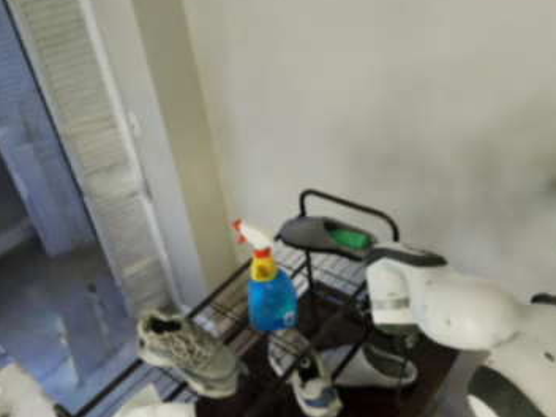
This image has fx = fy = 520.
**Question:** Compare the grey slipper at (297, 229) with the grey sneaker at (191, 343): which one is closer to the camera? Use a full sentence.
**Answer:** Between the grey slipper at (297, 229) and the grey sneaker at (191, 343), the one that comes first in depth is the grey sneaker.

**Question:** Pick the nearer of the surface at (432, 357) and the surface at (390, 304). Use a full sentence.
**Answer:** Between the surface at (432, 357) and the surface at (390, 304), the lens is nearest to the surface at (390, 304).

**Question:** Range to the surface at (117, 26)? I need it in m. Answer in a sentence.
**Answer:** The camera's distance to the surface at (117, 26) comes out to 1.80 m.

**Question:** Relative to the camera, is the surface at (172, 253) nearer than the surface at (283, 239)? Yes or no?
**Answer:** no

